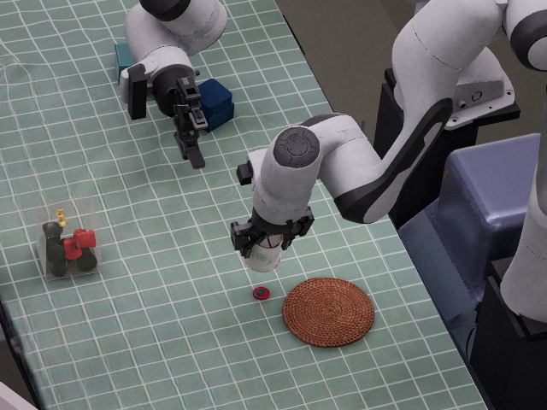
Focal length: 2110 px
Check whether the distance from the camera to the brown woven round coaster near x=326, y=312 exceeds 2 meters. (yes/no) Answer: Yes
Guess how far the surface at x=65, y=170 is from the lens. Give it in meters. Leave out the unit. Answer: 3.7
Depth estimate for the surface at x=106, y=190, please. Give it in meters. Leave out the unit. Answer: 3.7
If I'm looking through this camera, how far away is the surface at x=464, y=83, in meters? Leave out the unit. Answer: 3.8
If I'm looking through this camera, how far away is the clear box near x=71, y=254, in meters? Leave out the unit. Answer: 3.5
